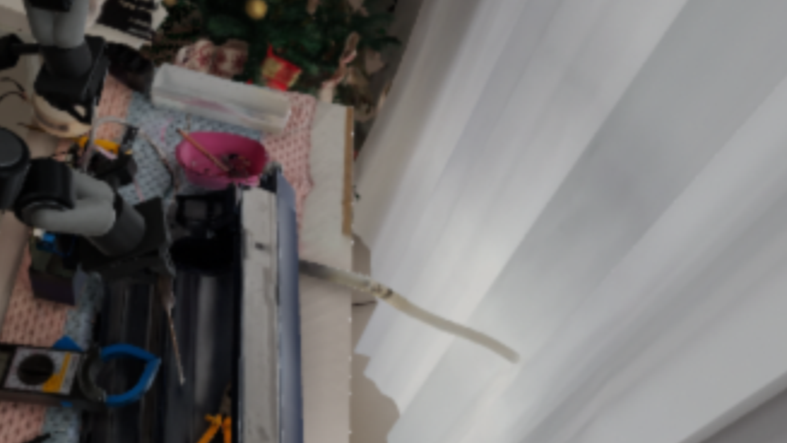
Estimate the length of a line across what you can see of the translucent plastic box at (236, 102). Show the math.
Physical span ≈ 21.3 cm
Edges: (151, 81), (288, 116)
Span in pixels = √((288 − 151)² + (116 − 81)²) = 141 px
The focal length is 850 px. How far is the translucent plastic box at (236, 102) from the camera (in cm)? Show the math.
Depth = focal length × physical span ÷ span in pixels = 850 × 21.3 ÷ 141 = 128.4 cm
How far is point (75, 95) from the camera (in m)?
1.07
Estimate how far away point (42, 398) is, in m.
1.01
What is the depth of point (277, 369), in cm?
97.6
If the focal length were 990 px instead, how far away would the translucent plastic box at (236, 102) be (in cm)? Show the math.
Depth = focal length × physical span ÷ span in pixels = 990 × 21.3 ÷ 141 = 149.6 cm
